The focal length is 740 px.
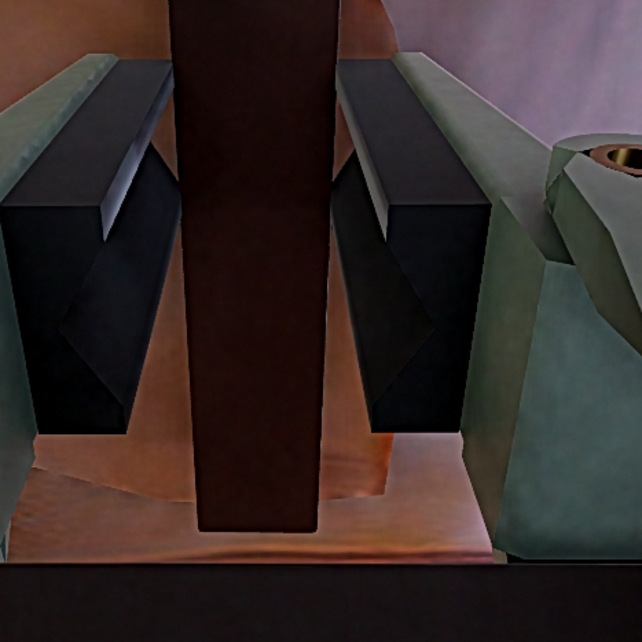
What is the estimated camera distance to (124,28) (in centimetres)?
10.7

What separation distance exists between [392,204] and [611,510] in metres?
0.026

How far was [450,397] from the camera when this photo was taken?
0.208 feet

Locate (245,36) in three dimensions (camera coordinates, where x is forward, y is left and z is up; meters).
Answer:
(0.090, 0.009, 0.036)

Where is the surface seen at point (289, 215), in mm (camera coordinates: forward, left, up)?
(104, 5, 15)

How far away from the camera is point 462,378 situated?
0.063m

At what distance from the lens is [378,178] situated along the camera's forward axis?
0.191ft

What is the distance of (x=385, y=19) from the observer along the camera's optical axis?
0.359 ft

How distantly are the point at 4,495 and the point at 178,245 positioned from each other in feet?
0.253

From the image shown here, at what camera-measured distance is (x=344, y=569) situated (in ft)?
0.082

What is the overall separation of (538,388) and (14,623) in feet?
0.115

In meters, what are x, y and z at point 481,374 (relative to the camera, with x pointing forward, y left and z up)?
(0.058, -0.012, -0.004)

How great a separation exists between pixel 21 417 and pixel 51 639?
3.9cm

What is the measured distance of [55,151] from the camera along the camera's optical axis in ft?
0.202

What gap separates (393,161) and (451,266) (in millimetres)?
11

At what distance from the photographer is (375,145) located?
65mm

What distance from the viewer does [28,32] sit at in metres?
0.107
